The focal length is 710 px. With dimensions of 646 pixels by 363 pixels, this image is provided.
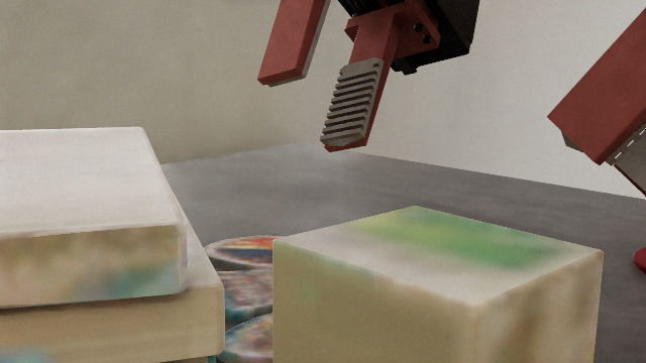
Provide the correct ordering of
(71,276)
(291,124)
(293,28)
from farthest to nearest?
(291,124) → (293,28) → (71,276)

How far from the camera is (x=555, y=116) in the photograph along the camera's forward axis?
0.18 m

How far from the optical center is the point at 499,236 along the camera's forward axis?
255mm

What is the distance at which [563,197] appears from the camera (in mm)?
620

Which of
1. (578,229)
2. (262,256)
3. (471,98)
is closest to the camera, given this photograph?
(262,256)

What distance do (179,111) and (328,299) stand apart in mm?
547

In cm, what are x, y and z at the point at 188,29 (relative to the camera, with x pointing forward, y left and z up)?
(73.8, 13.9, 15.7)

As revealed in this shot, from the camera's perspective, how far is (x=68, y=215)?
250 millimetres

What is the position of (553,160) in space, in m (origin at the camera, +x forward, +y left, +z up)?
(1.440, -0.465, 0.042)

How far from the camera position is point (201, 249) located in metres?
0.30

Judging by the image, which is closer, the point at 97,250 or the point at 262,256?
the point at 97,250

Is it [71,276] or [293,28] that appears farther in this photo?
[293,28]

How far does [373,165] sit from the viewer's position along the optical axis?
0.75m

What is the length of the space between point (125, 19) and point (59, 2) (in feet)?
0.22

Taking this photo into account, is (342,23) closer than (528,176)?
Yes

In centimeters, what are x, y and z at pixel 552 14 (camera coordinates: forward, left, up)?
(134.1, -43.1, 31.4)

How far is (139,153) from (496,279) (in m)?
0.21

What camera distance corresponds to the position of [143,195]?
0.28 metres

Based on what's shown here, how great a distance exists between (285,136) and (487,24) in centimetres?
48.4

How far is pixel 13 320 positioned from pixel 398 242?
0.13m

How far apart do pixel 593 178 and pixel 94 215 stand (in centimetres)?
152.4

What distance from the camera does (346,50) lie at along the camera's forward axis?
0.93 metres

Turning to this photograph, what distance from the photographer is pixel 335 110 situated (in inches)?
11.91
